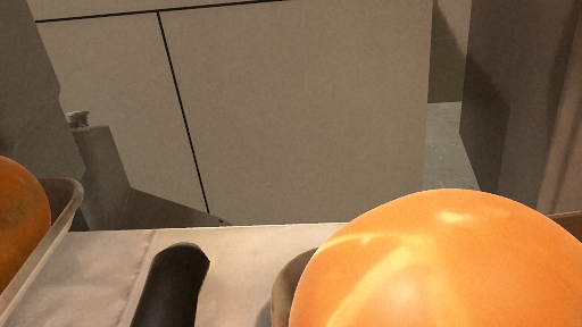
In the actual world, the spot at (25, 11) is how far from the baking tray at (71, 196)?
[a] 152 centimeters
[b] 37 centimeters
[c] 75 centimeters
[b]

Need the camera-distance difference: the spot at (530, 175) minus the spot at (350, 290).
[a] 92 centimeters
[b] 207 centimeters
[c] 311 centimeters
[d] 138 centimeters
[a]

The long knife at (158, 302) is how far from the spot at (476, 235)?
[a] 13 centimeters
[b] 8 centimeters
[a]

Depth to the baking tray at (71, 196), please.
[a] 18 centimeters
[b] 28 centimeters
[b]

